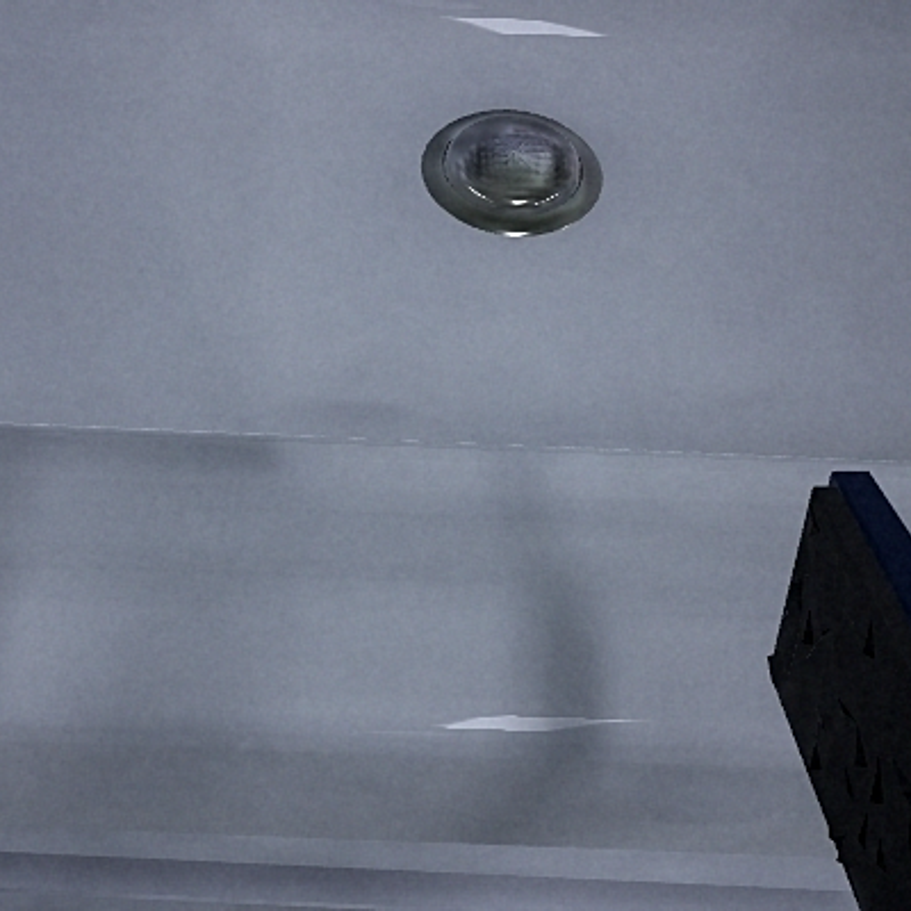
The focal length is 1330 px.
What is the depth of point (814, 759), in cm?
12.8
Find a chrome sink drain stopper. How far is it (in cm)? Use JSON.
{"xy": [509, 158], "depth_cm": 48.7}
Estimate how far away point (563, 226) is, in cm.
48.1
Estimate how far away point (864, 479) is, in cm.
12.9
